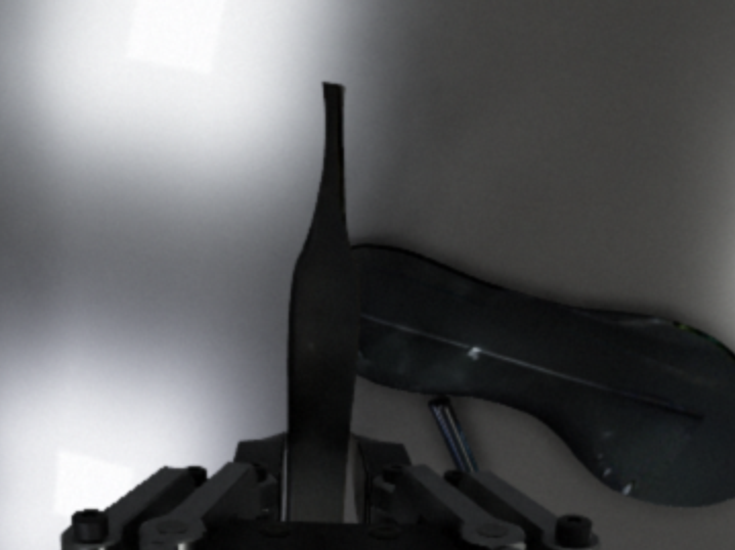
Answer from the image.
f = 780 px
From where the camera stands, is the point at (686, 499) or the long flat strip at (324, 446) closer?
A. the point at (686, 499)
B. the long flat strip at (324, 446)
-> B. the long flat strip at (324, 446)
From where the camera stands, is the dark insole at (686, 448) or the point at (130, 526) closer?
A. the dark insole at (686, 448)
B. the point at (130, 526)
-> B. the point at (130, 526)
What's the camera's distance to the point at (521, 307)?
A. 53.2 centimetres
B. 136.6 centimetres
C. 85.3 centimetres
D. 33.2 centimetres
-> D. 33.2 centimetres
